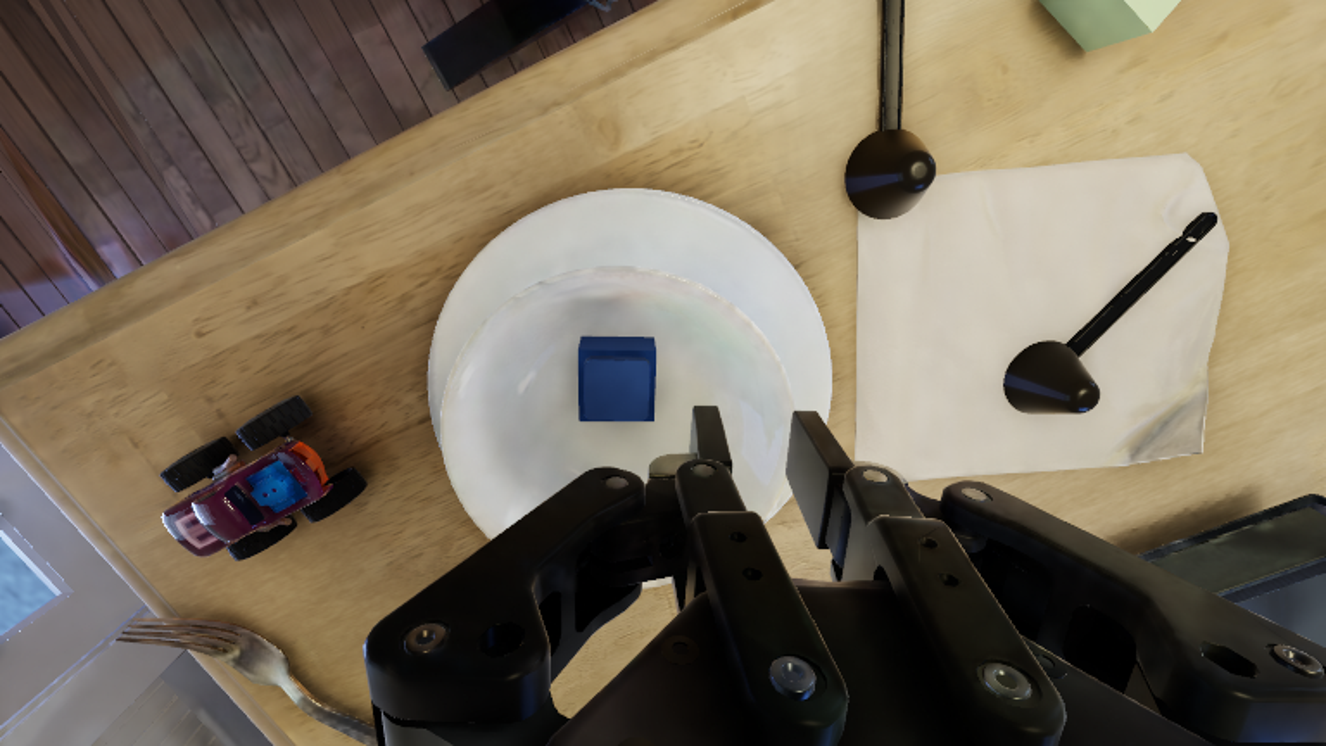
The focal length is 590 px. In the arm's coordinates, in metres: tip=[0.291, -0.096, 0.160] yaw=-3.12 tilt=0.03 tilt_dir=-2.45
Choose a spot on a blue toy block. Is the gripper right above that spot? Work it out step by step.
Blue toy block: at (624, 370)
Spot straight below the gripper: (712, 355)
Offset right in the image ≈ -0.038 m
Offset up in the image ≈ -0.002 m
Image right, in the arm's axes = (cos(yaw), sin(yaw)) = (cos(-3.12), sin(-3.12)) = (-1.000, -0.022)
Image up, in the arm's axes = (-sin(yaw), cos(yaw)) = (0.022, -1.000)
Move = offset right × image right + offset up × image up = -0.038 × (-1.000, -0.022) + (-0.002) × (0.022, -1.000) = (0.038, 0.003) m
Goal = tip + move = (0.291, -0.096) + (0.038, 0.003) = (0.329, -0.093) m
Distance to move = √(0.038² + 0.003²) = 0.038 m
Lined up (within 0.02 m)? 0.038 ≥ 0.02, so no
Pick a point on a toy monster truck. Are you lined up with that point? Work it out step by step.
Toy monster truck: at (244, 493)
Spot straight below the gripper: (712, 355)
Offset right in the image ≈ -0.186 m
Offset up in the image ≈ -0.054 m
Image right, in the arm's axes = (cos(yaw), sin(yaw)) = (cos(-3.12), sin(-3.12)) = (-1.000, -0.022)
Image up, in the arm's axes = (-sin(yaw), cos(yaw)) = (0.022, -1.000)
Move = offset right × image right + offset up × image up = -0.186 × (-1.000, -0.022) + (-0.054) × (0.022, -1.000) = (0.185, 0.058) m
Goal = tip + move = (0.291, -0.096) + (0.185, 0.058) = (0.476, -0.038) m
Distance to move = √(0.185² + 0.058²) = 0.194 m
Lined up (within 0.02 m)? 0.194 ≥ 0.02, so no
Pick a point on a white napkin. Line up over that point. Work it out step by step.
White napkin: at (957, 256)
Spot straight below the gripper: (712, 355)
Offset right in the image ≈ 0.106 m
Offset up in the image ≈ 0.045 m
Image right, in the arm's axes = (cos(yaw), sin(yaw)) = (cos(-3.12), sin(-3.12)) = (-1.000, -0.022)
Image up, in the arm's axes = (-sin(yaw), cos(yaw)) = (0.022, -1.000)
Move = offset right × image right + offset up × image up = 0.106 × (-1.000, -0.022) + 0.045 × (0.022, -1.000) = (-0.105, -0.047) m
Goal = tip + move = (0.291, -0.096) + (-0.105, -0.047) = (0.186, -0.143) m
Distance to move = √((-0.105)² + (-0.047)²) = 0.115 m
Lined up to begin with (within 0.02 m)? 0.115 ≥ 0.02, so no
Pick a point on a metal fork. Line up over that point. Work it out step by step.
Metal fork: at (275, 662)
Spot straight below the gripper: (712, 355)
Offset right in the image ≈ -0.215 m
Offset up in the image ≈ -0.174 m
Image right, in the arm's axes = (cos(yaw), sin(yaw)) = (cos(-3.12), sin(-3.12)) = (-1.000, -0.022)
Image up, in the arm's axes = (-sin(yaw), cos(yaw)) = (0.022, -1.000)
Move = offset right × image right + offset up × image up = -0.215 × (-1.000, -0.022) + (-0.174) × (0.022, -1.000) = (0.211, 0.179) m
Goal = tip + move = (0.291, -0.096) + (0.211, 0.179) = (0.502, 0.083) m
Distance to move = √(0.211² + 0.179²) = 0.277 m
Lined up to begin with (within 0.02 m)? 0.277 ≥ 0.02, so no
